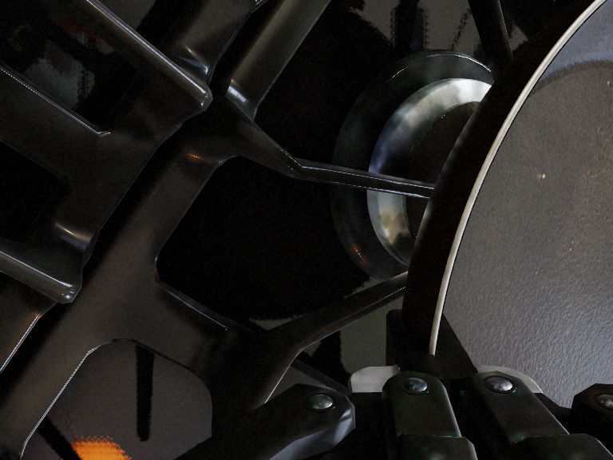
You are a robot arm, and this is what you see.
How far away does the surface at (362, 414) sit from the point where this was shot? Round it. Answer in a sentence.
The distance between the lens and the surface at (362, 414) is 12 centimetres.
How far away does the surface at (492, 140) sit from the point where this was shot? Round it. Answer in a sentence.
The distance between the lens and the surface at (492, 140) is 14 centimetres.
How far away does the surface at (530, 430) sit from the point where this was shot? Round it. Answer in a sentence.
The distance between the lens and the surface at (530, 430) is 10 centimetres.
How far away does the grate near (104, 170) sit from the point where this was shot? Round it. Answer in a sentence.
The distance between the lens and the grate near (104, 170) is 19 centimetres.
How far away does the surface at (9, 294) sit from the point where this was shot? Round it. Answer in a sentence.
The distance between the lens and the surface at (9, 294) is 19 centimetres.
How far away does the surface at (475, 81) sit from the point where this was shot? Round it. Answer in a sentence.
The distance between the lens and the surface at (475, 81) is 27 centimetres.
